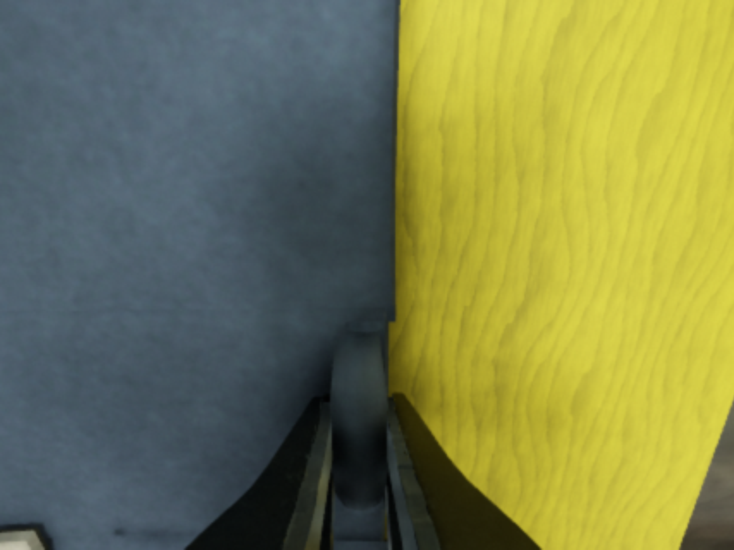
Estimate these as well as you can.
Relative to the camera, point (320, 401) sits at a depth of 9 cm.
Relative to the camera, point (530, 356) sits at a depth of 10 cm.
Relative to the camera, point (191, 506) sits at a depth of 11 cm.
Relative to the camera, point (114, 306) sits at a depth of 9 cm.
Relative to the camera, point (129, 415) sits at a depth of 10 cm.
